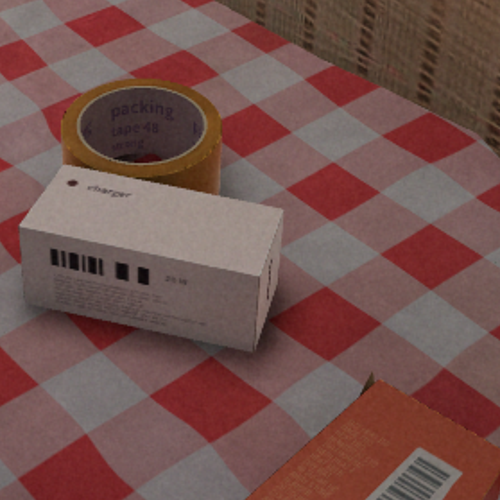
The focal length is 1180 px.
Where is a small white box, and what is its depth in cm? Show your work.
Pixel: (171, 237)
Edge pixels: (18, 227), (277, 282)
Size in the image = √((277 - 18)² + (282 - 227)²) = 265 px
Actual size ≈ 15.2 cm
Distance from the camera = focal length · actual size / size in the image = 1180 · 15.2 / 265 = 67.7 cm
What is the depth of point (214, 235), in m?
0.674
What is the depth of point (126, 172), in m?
0.719
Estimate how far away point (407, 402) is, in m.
0.588
